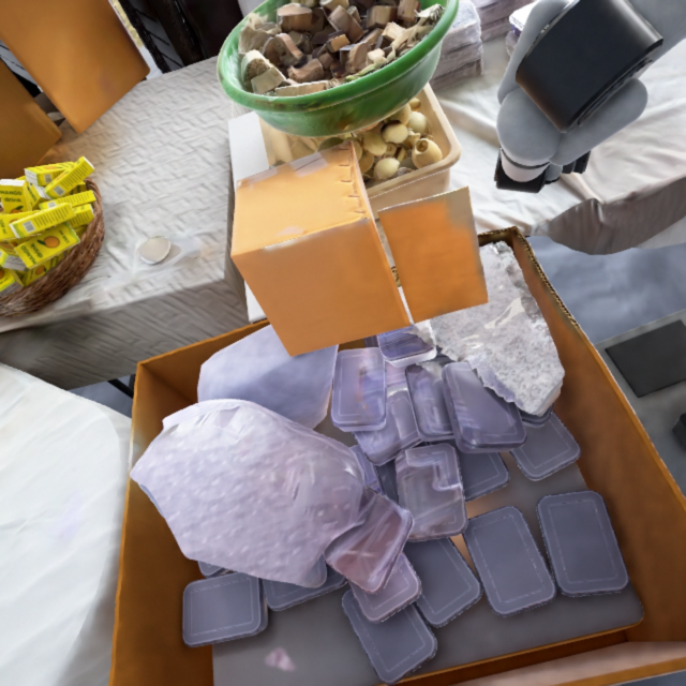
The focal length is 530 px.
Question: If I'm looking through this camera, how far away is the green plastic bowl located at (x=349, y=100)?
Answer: 0.817 metres

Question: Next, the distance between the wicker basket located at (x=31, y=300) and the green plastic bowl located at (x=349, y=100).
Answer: 0.807 metres

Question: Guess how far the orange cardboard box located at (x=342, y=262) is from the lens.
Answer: 0.683 metres

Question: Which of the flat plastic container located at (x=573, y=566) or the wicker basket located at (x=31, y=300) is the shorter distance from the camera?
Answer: the flat plastic container

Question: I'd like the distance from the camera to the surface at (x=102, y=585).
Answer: 0.853 metres

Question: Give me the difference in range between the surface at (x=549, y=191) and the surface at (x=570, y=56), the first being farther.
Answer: 0.547 metres

